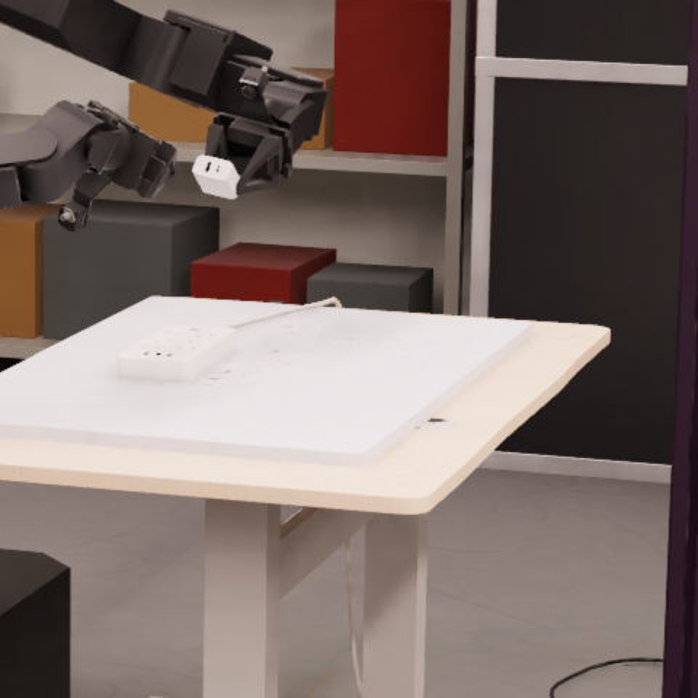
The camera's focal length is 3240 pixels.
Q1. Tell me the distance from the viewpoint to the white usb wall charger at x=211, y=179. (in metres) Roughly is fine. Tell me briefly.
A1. It's about 3.9 metres away.

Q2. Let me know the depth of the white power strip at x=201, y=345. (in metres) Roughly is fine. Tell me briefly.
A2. Its depth is about 3.8 metres.

